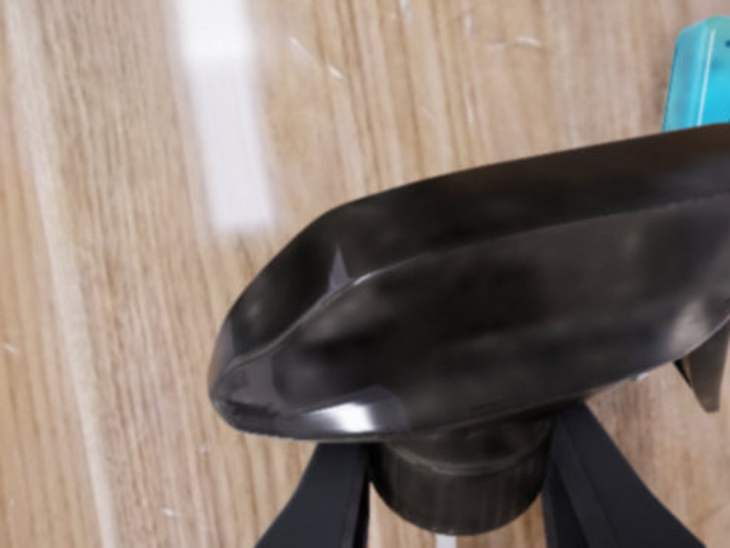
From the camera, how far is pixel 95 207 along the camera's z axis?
0.285 metres

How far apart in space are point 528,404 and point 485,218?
0.086 feet

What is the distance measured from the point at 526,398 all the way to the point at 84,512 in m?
0.257

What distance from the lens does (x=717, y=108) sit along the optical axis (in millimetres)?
248

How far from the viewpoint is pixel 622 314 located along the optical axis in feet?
0.322

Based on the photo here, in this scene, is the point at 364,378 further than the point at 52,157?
No

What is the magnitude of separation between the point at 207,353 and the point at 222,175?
70 millimetres

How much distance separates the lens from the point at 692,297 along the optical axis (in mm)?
100

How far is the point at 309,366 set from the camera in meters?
0.093

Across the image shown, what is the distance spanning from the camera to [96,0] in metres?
0.275

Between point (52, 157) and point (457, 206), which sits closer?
point (457, 206)

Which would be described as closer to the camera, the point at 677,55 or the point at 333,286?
the point at 333,286

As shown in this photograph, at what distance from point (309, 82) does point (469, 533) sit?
0.201m

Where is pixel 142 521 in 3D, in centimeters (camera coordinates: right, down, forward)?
(-9.0, 10.0, 30.2)

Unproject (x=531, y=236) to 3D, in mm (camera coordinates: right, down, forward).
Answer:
(20, -4, 87)

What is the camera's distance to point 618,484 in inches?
3.79

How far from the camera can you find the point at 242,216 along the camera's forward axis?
286mm

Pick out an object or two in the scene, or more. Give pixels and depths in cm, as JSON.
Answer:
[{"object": "black spray nozzle", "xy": [637, 233], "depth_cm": 9.0}]
